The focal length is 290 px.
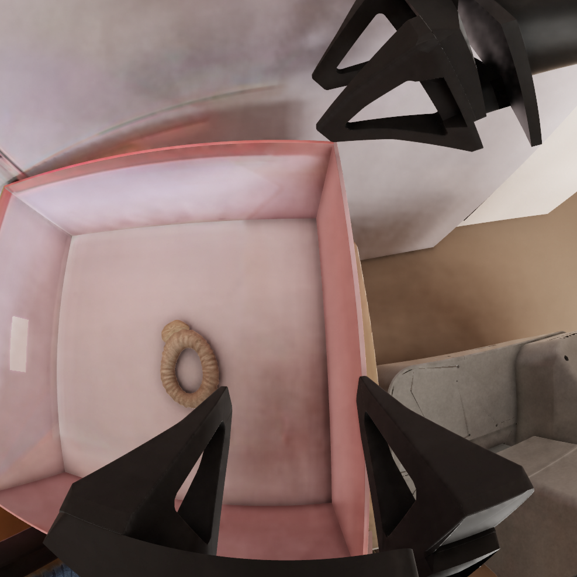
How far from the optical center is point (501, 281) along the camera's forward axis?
72.2 centimetres

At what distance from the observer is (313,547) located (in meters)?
0.150

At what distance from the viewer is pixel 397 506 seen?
7.3cm

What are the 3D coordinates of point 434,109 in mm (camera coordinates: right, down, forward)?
(158, -193, 241)

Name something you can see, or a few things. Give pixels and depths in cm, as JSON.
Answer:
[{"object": "tan ridged ring", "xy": [182, 338], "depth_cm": 24.0}]

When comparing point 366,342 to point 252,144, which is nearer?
point 252,144

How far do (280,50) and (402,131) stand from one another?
0.428 ft

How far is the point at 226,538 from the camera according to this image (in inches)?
6.31

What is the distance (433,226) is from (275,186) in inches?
19.46

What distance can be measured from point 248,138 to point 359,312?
0.209m

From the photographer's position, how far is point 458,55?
0.199 ft

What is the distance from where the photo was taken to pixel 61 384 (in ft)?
0.801

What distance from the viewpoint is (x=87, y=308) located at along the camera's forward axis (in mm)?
267

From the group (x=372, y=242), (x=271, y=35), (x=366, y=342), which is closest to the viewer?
(x=271, y=35)

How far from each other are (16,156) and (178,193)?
18.2 centimetres

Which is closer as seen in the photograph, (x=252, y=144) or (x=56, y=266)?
(x=252, y=144)

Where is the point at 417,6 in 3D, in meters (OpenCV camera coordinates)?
(0.048, -0.105, 0.063)

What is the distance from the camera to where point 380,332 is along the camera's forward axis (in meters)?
0.691
